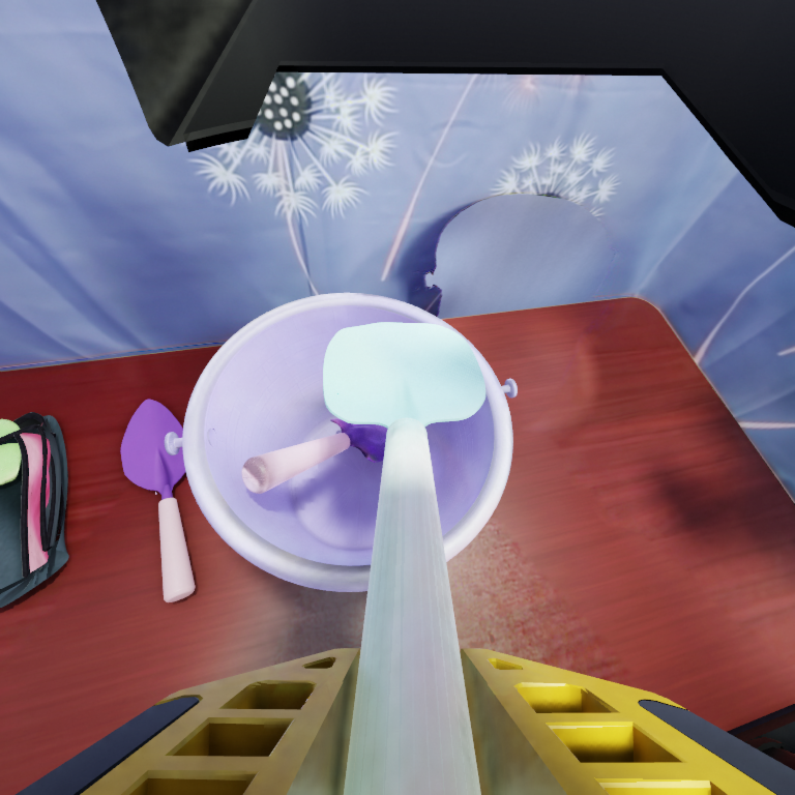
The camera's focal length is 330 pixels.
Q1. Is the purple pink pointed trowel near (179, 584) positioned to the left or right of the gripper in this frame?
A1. left

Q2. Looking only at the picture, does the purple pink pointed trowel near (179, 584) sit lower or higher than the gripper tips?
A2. higher

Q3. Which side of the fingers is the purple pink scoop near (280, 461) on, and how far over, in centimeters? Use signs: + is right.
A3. -8.2

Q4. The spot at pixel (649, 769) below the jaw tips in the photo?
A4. yes

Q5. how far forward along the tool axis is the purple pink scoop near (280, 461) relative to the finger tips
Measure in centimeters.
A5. 14.8

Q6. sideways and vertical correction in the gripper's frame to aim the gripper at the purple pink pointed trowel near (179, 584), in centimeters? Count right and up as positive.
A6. (-19.4, -9.6)

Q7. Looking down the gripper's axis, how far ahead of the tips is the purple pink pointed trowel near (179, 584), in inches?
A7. 8.6

